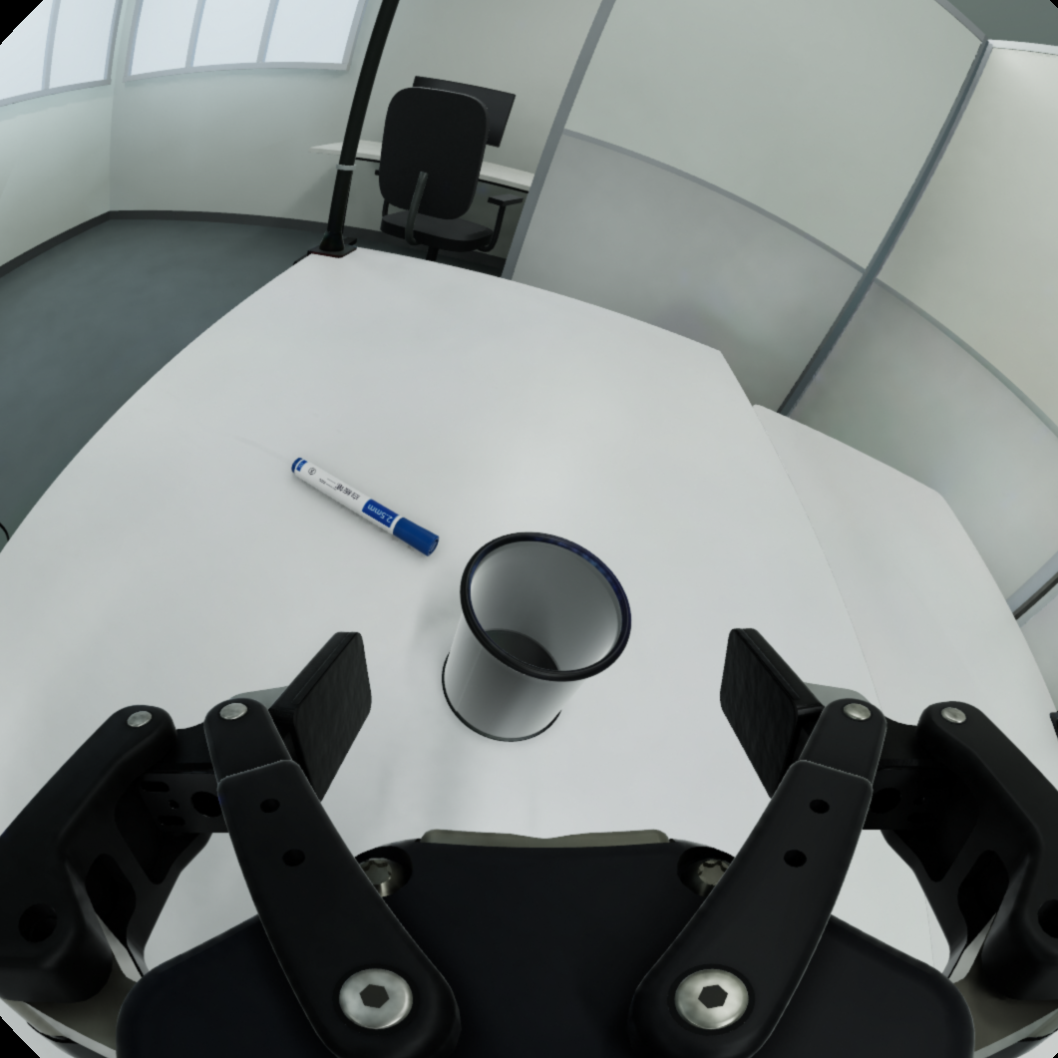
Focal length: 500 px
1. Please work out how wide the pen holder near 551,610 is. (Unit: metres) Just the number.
0.09
